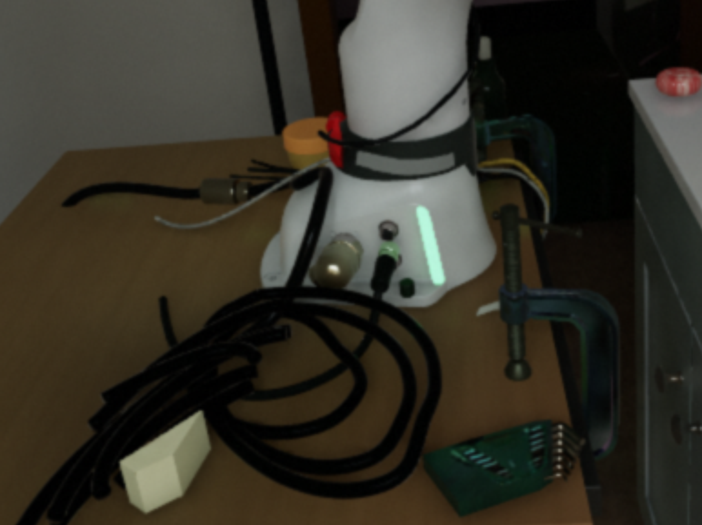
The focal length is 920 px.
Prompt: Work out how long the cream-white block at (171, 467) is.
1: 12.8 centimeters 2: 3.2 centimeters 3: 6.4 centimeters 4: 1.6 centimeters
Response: 3

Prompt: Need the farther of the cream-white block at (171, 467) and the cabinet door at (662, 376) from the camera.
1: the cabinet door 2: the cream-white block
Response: 1

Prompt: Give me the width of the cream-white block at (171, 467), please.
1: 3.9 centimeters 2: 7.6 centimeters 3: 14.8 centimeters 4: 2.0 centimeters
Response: 1

